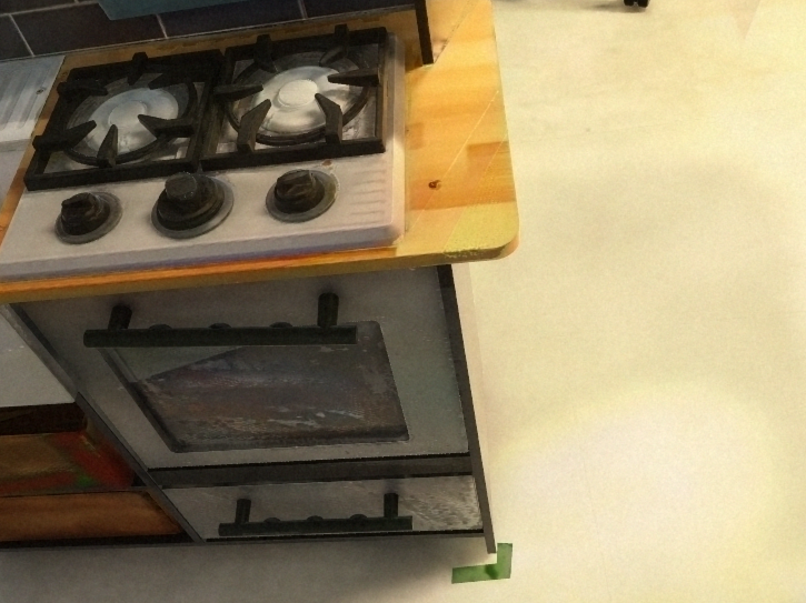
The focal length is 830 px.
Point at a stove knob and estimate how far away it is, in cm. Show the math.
Position in the image: (294, 189)
Edges: (273, 191), (324, 191)
Size in pixels = 324 - 273 = 51 px
Actual size ≈ 3.5 cm
Distance from the camera = focal length × actual size / size in pixels = 830 × 3.5 / 51 = 57.0 cm
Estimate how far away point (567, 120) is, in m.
1.428
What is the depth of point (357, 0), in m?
0.720
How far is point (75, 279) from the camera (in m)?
0.586
